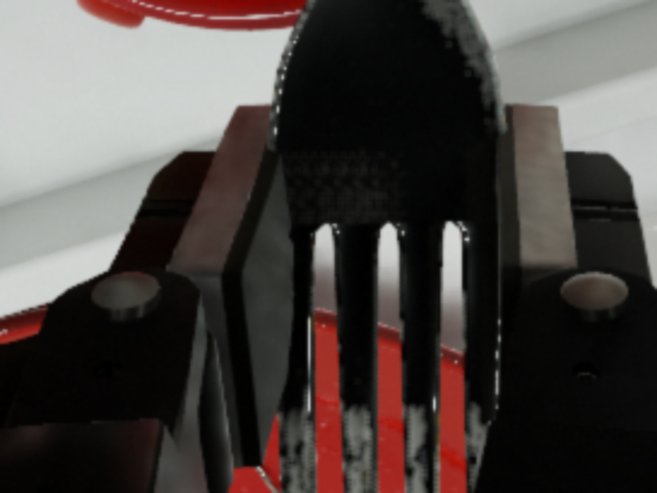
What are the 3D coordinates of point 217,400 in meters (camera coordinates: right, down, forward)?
(-0.009, 0.012, 0.124)

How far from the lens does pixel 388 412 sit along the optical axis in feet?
1.252

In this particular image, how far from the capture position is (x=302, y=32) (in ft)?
0.468

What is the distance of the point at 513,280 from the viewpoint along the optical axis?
124 millimetres

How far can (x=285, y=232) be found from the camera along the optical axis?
0.480 ft

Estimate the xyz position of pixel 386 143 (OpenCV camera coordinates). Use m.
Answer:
(0.006, -0.010, 0.146)

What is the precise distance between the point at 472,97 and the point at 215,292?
1.36 inches

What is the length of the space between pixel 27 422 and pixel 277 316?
39mm

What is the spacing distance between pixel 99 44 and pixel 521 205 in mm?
212

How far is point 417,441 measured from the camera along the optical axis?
0.149m

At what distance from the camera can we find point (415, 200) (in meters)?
0.148

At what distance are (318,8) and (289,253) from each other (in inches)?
0.95

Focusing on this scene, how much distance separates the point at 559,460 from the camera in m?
0.092

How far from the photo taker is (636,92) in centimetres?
29.6
